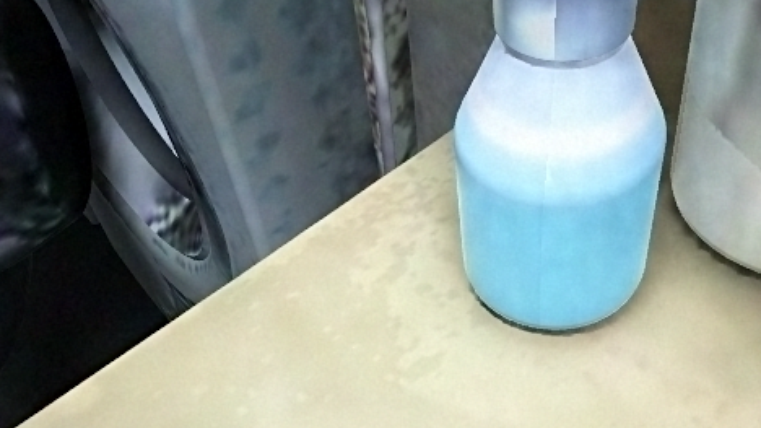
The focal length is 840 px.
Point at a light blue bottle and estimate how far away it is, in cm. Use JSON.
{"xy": [527, 210], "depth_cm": 15.2}
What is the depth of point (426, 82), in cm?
52.1
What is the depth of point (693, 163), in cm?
18.3
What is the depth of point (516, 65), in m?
0.142
